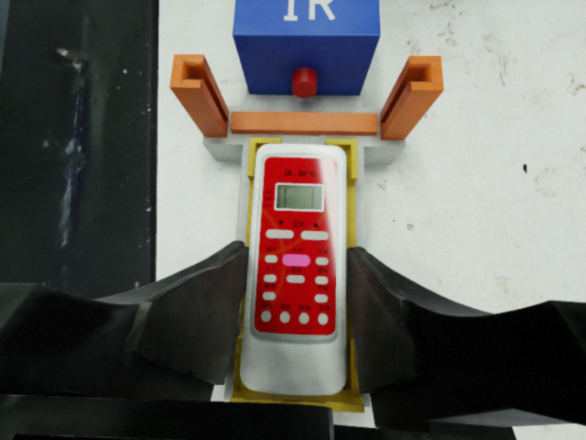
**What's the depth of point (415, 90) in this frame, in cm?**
12.8 cm

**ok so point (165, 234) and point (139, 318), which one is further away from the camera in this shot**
point (165, 234)

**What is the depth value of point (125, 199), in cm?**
20.6 cm

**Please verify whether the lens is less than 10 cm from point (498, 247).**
nope

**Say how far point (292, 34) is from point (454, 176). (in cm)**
15.6 cm

